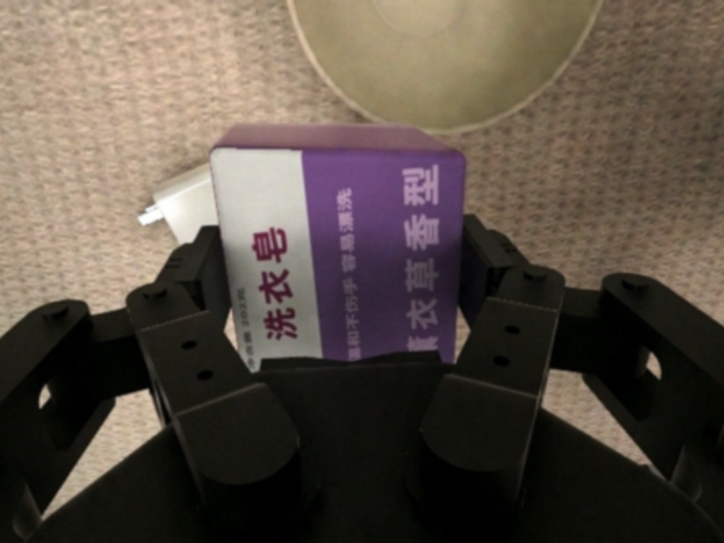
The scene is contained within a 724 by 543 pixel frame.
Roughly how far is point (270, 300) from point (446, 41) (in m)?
0.17

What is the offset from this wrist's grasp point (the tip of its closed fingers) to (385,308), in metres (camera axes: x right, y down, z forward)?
(0.013, 0.016, -0.010)

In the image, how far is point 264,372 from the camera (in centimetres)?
8.5

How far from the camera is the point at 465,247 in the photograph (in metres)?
0.13

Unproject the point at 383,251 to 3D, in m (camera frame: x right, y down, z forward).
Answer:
(0.006, -0.005, 0.135)

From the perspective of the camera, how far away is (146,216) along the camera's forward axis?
0.850 ft

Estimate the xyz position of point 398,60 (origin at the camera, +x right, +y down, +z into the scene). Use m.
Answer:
(0.017, -0.099, 0.243)

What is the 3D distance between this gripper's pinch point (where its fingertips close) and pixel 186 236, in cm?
13.5

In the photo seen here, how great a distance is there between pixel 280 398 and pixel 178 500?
2.1 centimetres

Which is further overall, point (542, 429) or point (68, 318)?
point (68, 318)

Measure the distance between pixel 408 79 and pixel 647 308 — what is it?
175 mm

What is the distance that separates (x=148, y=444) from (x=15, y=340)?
41 millimetres

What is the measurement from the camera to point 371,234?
132mm

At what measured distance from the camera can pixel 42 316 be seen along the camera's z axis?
0.10 m

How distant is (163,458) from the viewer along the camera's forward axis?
6.8 centimetres

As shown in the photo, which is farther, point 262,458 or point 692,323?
point 692,323

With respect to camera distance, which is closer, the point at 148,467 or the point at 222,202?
the point at 148,467

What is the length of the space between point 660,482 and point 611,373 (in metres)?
0.05

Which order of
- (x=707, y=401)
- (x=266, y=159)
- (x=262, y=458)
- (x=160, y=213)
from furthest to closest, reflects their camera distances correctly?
(x=160, y=213) → (x=266, y=159) → (x=707, y=401) → (x=262, y=458)

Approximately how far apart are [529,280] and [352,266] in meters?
0.05

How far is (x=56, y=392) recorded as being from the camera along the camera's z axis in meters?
0.10

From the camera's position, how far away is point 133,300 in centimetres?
10.4

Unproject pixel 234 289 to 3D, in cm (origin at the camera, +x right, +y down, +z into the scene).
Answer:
(-3.4, 0.5, 13.7)

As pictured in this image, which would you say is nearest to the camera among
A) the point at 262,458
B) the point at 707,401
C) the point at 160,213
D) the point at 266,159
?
the point at 262,458

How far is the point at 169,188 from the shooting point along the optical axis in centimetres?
25.0

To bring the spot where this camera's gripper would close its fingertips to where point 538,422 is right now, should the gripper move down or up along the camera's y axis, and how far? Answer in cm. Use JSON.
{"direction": "down", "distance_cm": 2.7}

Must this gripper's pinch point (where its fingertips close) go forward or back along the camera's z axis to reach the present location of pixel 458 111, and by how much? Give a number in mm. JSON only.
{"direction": "forward", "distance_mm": 75}
